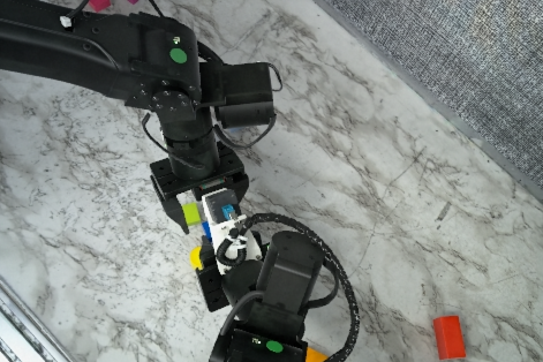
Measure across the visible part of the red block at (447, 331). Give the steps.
Actual size ≈ 6.2 cm
Endpoints: (445, 316), (453, 359)
Size in the image = √((453 - 445)² + (359 - 316)²) = 44 px
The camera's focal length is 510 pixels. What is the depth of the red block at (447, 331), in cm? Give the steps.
Depth = focal length × actual size / size in the image = 510 × 6.2 / 44 = 71.9 cm
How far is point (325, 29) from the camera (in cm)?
94.4
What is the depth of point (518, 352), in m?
0.78
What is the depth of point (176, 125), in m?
0.54
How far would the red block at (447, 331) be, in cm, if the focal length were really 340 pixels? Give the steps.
Depth = focal length × actual size / size in the image = 340 × 6.2 / 44 = 47.9 cm
